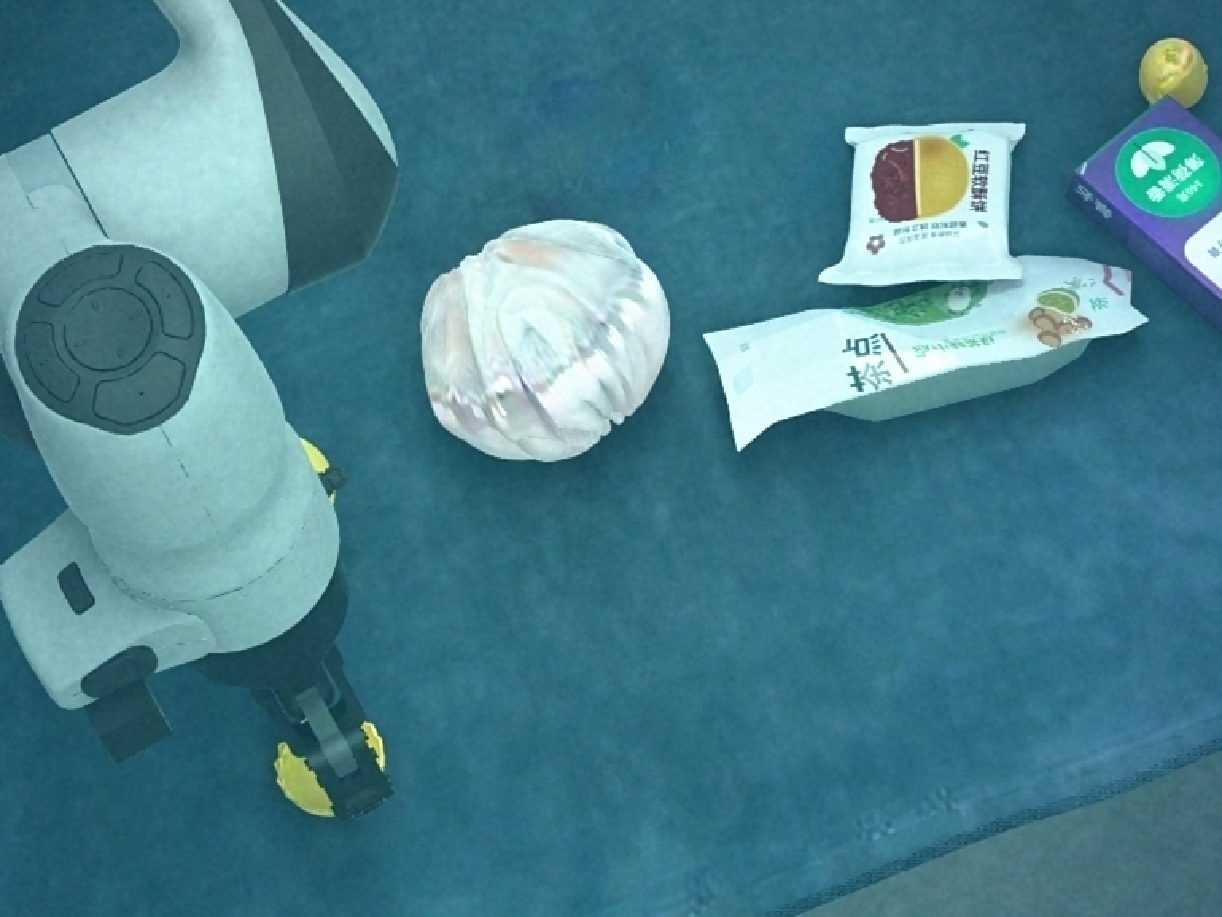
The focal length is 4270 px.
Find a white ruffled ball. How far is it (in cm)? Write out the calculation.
Pixel: (502, 381)
Edges: (437, 418), (645, 265)
Apparent span = √((645 - 437)² + (418 - 265)²) = 258 px
Real span ≈ 11.2 cm
Distance from the camera = focal length · real span / apparent span = 4270 · 11.2 / 258 = 185.4 cm
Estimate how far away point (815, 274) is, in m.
1.926
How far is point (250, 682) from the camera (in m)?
1.681
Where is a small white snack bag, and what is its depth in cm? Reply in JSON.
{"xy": [930, 207], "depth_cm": 189.4}
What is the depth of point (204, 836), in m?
1.844
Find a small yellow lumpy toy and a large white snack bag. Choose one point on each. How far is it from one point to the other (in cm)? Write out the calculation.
Small yellow lumpy toy: pixel (1163, 70), depth ≈ 191.2 cm
Large white snack bag: pixel (879, 349), depth ≈ 183.5 cm
Gap in the image plane ≈ 18.3 cm
Depth gap = 191.2 - 183.5 = 7.7 cm
Distance = √(gap in the image plane² + depth gap²) = √(18.3² + 7.7²) = 19.9 cm
